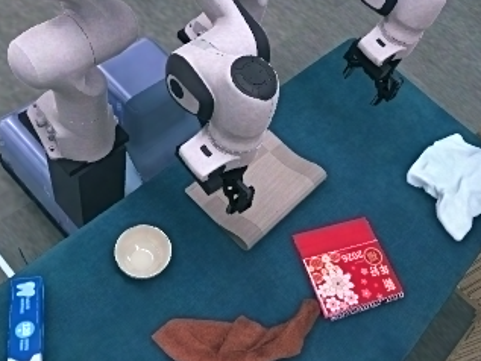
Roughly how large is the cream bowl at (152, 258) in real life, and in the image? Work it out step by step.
True span ≈ 11.7 cm
Endpoints: (115, 251), (171, 251)
Span in the image = 171 - 115 = 56 px
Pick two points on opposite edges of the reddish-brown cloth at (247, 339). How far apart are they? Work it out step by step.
True span ≈ 31.1 cm
Endpoints: (165, 352), (309, 330)
Span in the image = √((309 - 165)² + (352 - 330)²) = 146 px
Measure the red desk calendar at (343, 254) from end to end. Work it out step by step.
True span ≈ 20.5 cm
Endpoints: (332, 226), (364, 306)
Span in the image = √((364 - 332)² + (306 - 226)²) = 86 px
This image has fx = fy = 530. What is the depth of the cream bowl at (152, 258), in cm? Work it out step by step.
Distance from the camera = focal length · true span / span in the image = 530 · 11.7 / 56 = 110.7 cm
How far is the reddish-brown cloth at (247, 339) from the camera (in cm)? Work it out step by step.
Distance from the camera = focal length · true span / span in the image = 530 · 31.1 / 146 = 112.9 cm
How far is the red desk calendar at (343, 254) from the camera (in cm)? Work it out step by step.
Distance from the camera = focal length · true span / span in the image = 530 · 20.5 / 86 = 126.3 cm
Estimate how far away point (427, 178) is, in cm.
143.9
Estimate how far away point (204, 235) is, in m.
1.238
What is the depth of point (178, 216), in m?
1.249
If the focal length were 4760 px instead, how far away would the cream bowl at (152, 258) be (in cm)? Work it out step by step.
Distance from the camera = focal length · true span / span in the image = 4760 · 11.7 / 56 = 994.5 cm
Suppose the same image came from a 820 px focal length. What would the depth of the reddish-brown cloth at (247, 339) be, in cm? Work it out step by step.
Distance from the camera = focal length · true span / span in the image = 820 · 31.1 / 146 = 174.7 cm
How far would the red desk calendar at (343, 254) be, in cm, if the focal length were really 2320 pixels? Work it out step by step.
Distance from the camera = focal length · true span / span in the image = 2320 · 20.5 / 86 = 553.0 cm
